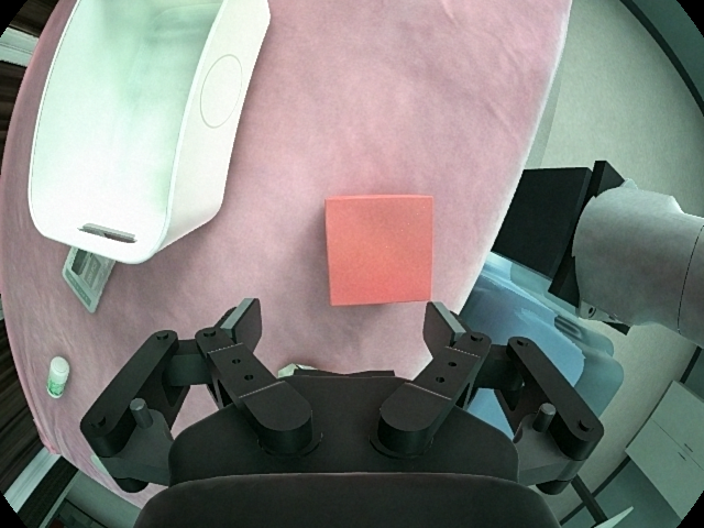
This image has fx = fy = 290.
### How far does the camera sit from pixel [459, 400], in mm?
81 mm

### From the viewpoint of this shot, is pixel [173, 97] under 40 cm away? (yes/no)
yes

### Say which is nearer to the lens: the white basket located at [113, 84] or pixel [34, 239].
the white basket located at [113, 84]

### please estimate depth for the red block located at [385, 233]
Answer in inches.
7.3 in

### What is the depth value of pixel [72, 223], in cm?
16.1 cm

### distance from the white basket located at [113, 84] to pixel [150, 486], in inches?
27.4 in

